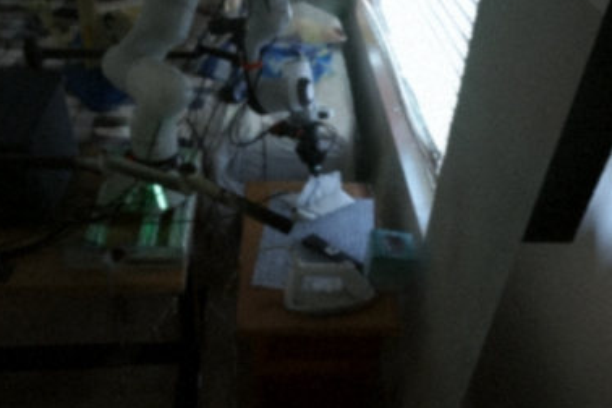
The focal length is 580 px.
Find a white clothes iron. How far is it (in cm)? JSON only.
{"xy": [335, 298], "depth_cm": 149.1}
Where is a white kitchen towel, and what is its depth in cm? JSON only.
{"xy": [314, 198], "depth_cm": 186.2}
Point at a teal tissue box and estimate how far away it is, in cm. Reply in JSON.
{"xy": [389, 277], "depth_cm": 155.2}
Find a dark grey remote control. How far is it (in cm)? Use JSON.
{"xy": [310, 242], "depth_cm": 168.0}
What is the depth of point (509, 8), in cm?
104.7
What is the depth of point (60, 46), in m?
2.44
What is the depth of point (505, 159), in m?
1.05
